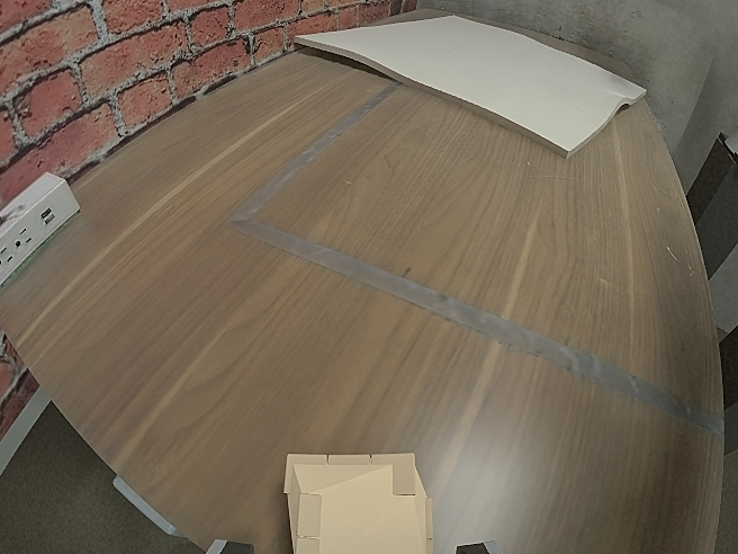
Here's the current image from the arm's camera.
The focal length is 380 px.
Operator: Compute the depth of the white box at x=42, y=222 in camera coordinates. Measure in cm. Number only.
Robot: 30.3
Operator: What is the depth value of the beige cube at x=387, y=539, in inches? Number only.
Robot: 4.8
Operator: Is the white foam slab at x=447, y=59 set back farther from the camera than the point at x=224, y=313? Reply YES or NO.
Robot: YES.
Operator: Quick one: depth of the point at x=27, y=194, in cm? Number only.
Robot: 30.4
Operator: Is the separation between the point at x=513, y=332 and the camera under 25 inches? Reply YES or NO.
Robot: YES.
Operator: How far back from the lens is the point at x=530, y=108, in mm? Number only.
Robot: 498
